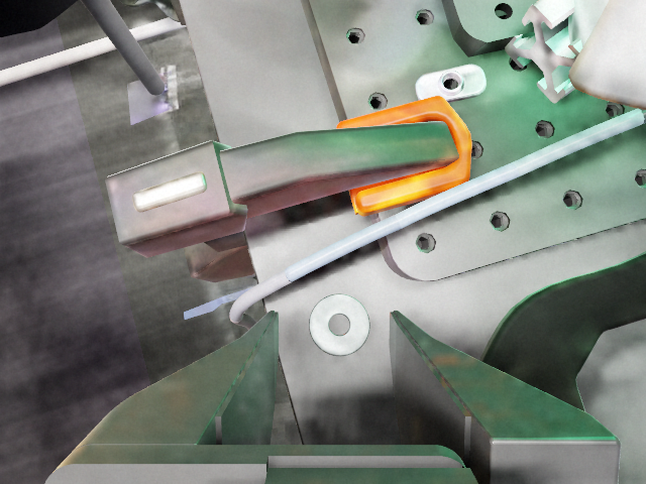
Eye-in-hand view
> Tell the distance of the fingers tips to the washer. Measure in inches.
0.5in
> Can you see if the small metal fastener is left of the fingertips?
no
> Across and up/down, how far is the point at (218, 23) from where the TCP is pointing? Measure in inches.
left 1.7in, up 4.2in
